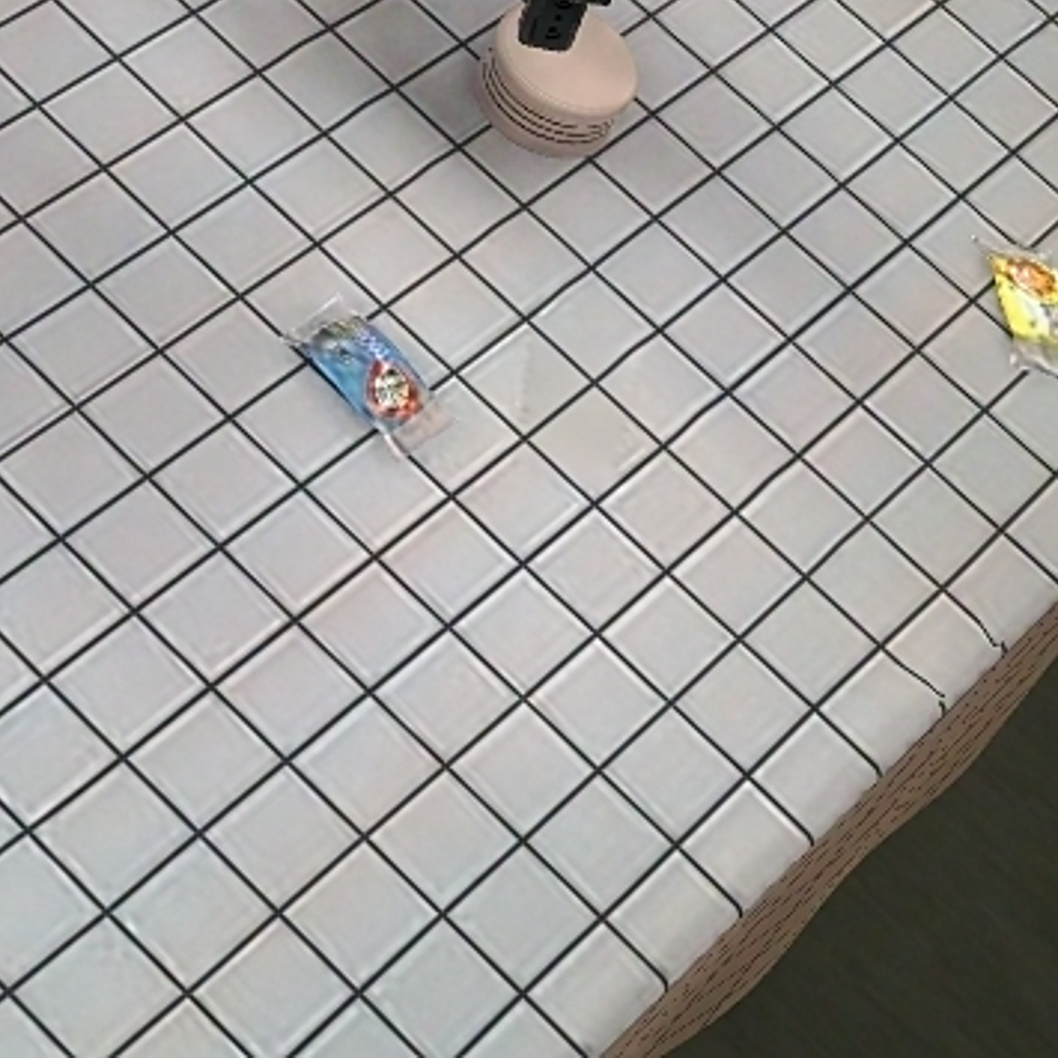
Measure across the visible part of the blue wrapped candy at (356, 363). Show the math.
Physical size ≈ 6.9 cm
Edges: (310, 316), (432, 440)
Size in pixels = √((432 - 310)² + (440 - 316)²) = 174 px
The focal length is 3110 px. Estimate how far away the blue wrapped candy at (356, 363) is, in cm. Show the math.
Depth = focal length · physical size / size in pixels = 3110 · 6.9 / 174 = 123.3 cm
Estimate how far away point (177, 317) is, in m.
1.193
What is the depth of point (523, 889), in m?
1.095
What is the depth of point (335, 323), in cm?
121.2
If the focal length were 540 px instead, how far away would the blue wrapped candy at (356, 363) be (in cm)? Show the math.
Depth = focal length · physical size / size in pixels = 540 · 6.9 / 174 = 21.4 cm
